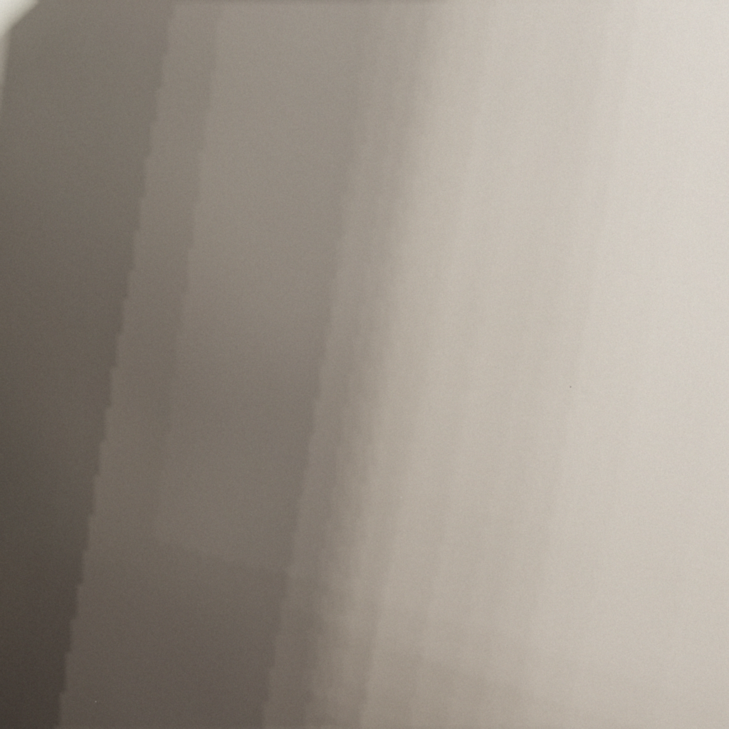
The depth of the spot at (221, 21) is 3.98 metres.
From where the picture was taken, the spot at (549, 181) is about 3.68 metres away.
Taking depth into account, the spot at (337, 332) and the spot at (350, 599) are 0.40 metres apart.
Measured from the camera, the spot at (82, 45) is 4.14 metres away.
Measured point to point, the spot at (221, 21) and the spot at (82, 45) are 0.27 metres apart.
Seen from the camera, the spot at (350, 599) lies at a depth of 3.92 metres.
